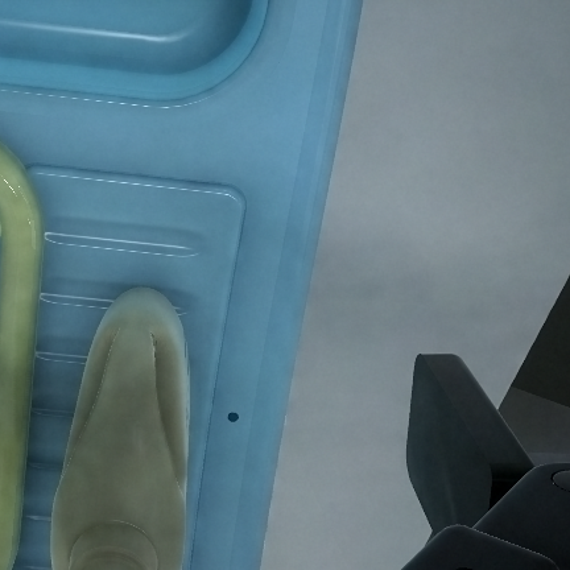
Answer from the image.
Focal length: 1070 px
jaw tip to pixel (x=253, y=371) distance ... 105 mm
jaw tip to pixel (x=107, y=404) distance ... 37 mm
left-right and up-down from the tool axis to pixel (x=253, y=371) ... right 29 mm / down 40 mm
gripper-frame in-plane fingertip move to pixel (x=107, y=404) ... left 7 mm / down 19 mm
